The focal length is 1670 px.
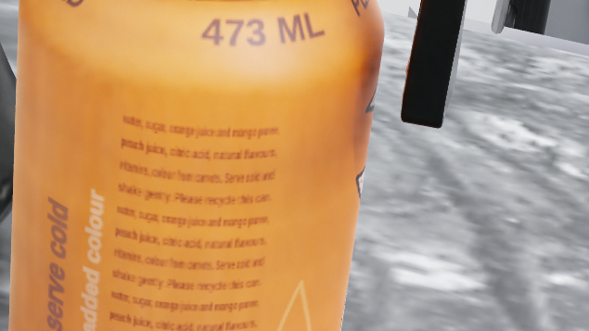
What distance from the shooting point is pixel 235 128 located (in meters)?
0.280

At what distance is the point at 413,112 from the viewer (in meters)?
0.287

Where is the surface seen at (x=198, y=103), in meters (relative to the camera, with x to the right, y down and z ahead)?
(-0.016, -0.010, 0.276)

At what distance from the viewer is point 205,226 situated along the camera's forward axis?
11.35 inches

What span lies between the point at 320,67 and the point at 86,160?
1.70 inches

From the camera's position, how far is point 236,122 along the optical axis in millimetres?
279

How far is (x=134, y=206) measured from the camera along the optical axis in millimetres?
287

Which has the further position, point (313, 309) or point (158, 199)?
point (313, 309)

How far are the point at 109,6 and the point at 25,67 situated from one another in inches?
0.97

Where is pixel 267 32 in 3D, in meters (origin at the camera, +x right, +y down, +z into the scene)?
(-0.004, -0.022, 0.278)

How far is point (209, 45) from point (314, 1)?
2.1cm

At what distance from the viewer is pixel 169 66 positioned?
0.275 m

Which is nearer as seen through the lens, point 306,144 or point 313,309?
point 306,144

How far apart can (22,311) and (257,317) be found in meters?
0.047

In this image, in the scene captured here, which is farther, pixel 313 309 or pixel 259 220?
pixel 313 309

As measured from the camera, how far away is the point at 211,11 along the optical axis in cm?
27.6

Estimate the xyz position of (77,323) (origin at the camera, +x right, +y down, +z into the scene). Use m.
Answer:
(-0.039, 0.029, 0.304)

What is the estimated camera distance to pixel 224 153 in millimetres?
282

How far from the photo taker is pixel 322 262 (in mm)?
306

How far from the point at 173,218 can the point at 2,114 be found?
7.19 inches

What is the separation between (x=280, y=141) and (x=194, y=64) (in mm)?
21
